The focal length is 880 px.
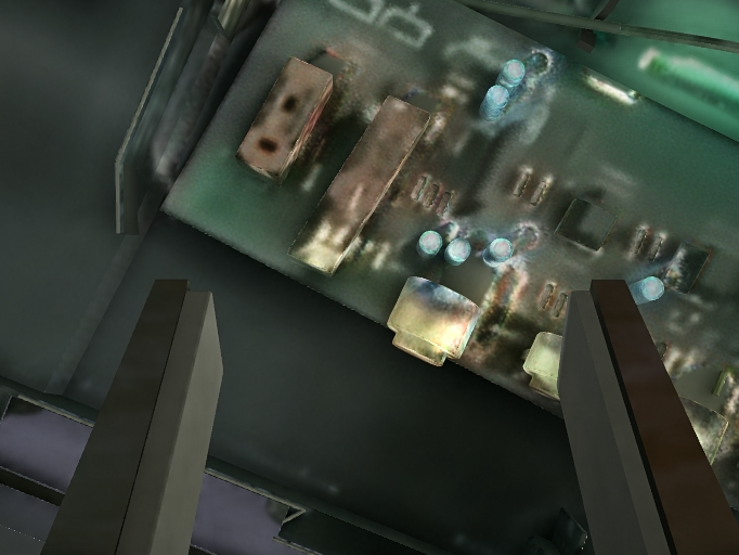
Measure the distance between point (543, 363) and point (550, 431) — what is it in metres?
0.032

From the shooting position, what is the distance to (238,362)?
8.16 inches

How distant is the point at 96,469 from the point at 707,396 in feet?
0.527

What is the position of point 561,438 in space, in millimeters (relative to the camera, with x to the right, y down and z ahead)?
(46, 39, 211)

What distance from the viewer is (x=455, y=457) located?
0.206 m

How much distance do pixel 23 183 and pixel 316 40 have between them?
78mm

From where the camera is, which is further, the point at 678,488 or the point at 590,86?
the point at 590,86

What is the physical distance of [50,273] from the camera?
0.668ft

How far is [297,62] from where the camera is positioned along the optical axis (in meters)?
0.201

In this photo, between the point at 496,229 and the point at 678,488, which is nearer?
the point at 678,488

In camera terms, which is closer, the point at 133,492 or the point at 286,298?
the point at 133,492

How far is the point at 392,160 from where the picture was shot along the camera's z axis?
0.200 metres

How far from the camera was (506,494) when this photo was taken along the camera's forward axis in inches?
8.08

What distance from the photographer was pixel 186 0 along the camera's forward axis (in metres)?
0.198

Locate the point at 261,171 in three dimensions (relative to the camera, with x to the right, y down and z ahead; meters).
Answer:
(-0.024, -0.024, 0.200)

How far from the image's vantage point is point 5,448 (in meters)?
0.230

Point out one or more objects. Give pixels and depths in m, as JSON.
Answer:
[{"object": "grey wire", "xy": [555, 16], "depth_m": 0.214}]

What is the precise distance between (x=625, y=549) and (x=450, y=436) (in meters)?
0.125
